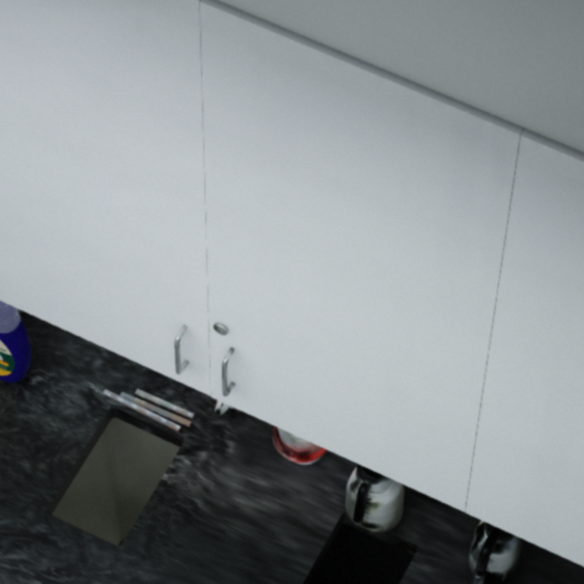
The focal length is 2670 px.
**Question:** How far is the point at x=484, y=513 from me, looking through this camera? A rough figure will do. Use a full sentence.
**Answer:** The depth of the point at x=484, y=513 is 13 ft.

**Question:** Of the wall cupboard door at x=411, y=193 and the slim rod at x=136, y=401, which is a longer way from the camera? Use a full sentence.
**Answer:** Of the two, the wall cupboard door at x=411, y=193 and the slim rod at x=136, y=401, the farther is the slim rod.

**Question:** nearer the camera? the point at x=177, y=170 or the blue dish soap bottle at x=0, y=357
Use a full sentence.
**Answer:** Comparing how far the point at x=177, y=170 and the blue dish soap bottle at x=0, y=357 are from the camera, the nearer is the point at x=177, y=170.

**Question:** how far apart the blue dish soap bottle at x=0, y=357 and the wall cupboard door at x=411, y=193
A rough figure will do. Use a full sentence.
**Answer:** Taking depth into account, the blue dish soap bottle at x=0, y=357 and the wall cupboard door at x=411, y=193 are 5 ft apart.

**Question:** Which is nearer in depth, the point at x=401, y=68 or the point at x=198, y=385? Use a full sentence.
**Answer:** Of the two, the point at x=401, y=68 and the point at x=198, y=385, the one nearest the camera is the point at x=401, y=68.

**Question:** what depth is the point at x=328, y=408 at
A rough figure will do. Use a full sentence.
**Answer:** The range from the camera to the point at x=328, y=408 is 13 ft.

